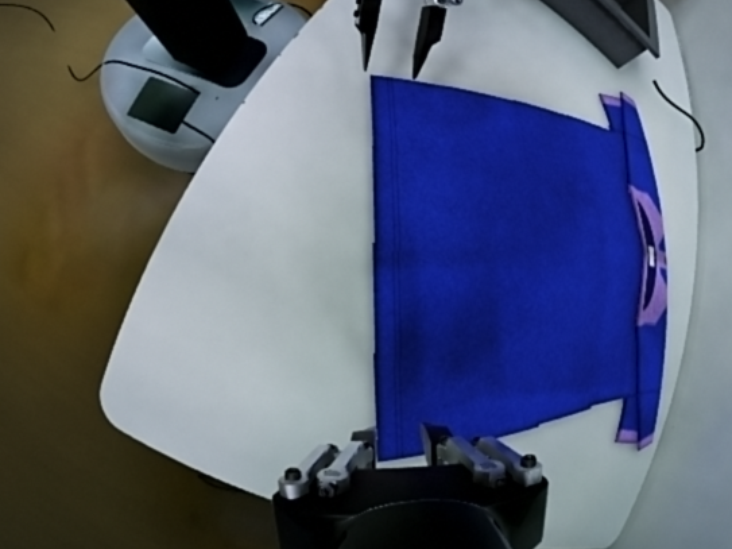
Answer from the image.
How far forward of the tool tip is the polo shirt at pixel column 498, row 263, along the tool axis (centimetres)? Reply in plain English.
Looking down the gripper's axis, the fingertips are behind the polo shirt at pixel column 498, row 263 by 6.6 centimetres.

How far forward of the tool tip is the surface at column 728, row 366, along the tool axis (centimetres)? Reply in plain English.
Looking down the gripper's axis, the fingertips are behind the surface at column 728, row 366 by 8.6 centimetres.

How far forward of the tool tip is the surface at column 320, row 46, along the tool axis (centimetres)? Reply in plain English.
Looking down the gripper's axis, the fingertips are behind the surface at column 320, row 46 by 3.0 centimetres.

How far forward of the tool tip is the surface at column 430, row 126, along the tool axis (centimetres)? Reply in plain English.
Looking down the gripper's axis, the fingertips are behind the surface at column 430, row 126 by 5.1 centimetres.

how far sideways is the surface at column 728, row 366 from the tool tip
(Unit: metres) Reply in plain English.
Lining my fingers up with the surface at column 728, row 366 takes a sideways move of 0.433 metres to the right.

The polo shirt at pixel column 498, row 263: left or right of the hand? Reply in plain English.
The polo shirt at pixel column 498, row 263 is positioned to the gripper's right.

